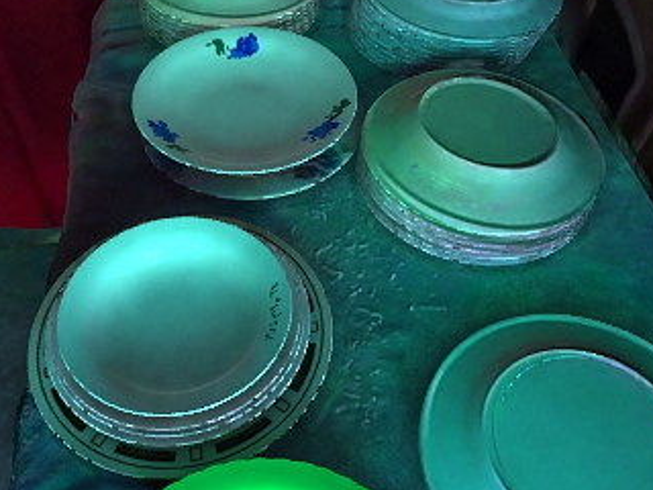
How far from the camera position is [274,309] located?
1.611 ft

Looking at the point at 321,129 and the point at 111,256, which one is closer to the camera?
the point at 111,256

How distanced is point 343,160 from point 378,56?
19.7 centimetres

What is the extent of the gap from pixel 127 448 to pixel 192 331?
0.106 meters

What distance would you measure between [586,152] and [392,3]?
285 mm

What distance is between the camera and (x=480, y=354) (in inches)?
20.38

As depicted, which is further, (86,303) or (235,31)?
(235,31)

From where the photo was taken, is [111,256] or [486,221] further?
[486,221]

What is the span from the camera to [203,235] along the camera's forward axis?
53.5 centimetres

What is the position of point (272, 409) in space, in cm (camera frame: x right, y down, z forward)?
(-4.2, 12.8, 47.3)

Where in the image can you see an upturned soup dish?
(517, 133)

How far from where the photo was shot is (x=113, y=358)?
0.479 m

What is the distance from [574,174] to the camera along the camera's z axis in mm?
618

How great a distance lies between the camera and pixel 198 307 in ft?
1.714

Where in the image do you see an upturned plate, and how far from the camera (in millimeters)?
(603,488), 437 millimeters

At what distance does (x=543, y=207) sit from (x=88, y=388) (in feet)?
1.408

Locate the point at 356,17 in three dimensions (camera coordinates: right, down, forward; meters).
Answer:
(0.036, -0.287, 0.805)

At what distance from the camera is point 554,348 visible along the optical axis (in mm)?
509

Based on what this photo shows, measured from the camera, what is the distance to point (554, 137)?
0.612 metres
